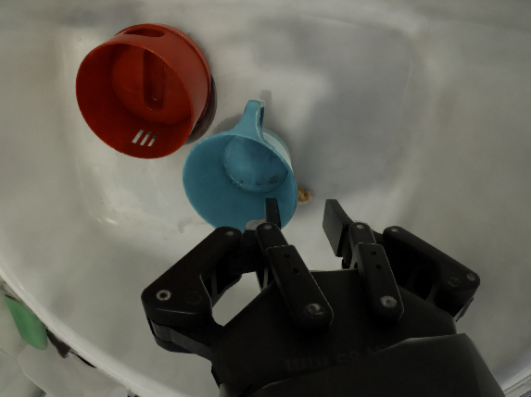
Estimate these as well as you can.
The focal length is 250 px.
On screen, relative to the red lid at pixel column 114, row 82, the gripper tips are lower.
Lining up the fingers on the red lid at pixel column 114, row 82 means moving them 186 mm to the left and 95 mm up.
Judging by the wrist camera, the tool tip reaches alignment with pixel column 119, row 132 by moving up.
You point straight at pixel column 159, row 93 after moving 137 mm to the left and 78 mm up.
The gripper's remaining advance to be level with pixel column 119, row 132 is 90 mm.
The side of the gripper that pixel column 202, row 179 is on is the left.
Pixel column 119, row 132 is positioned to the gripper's left.
